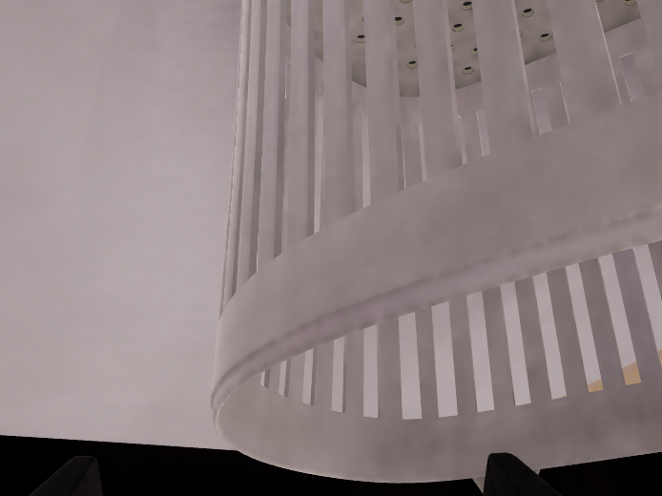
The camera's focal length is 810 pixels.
- What's the distance between the gripper's fingertips and pixel (364, 360) in m? Return JSON.
- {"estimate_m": 0.273}
- What's the distance between the gripper's fingertips and pixel (148, 435) in m? Return JSON.
- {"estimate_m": 0.411}
